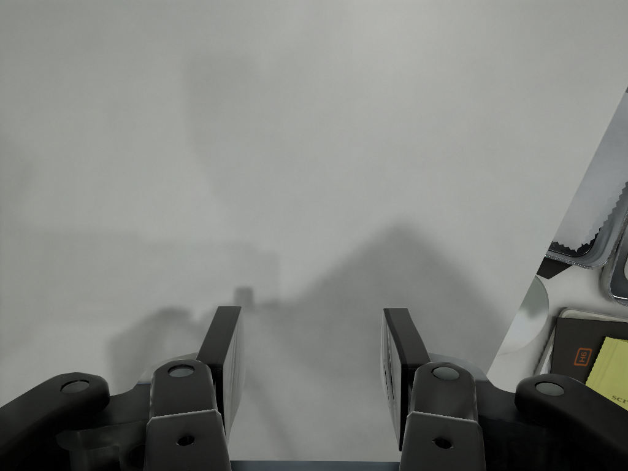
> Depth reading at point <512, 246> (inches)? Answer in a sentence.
It's about 8.1 in away.
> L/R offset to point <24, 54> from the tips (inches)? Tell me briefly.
4.0 in left.
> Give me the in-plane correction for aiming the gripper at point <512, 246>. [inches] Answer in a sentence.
The offset is 2.9 in right and 0.5 in up.
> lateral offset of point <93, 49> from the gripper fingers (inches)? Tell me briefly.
About 3.0 in left, I think.
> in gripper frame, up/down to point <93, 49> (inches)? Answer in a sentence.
That's 3.3 in up, gripper frame.
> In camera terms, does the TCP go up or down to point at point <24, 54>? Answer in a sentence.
The gripper should go up.
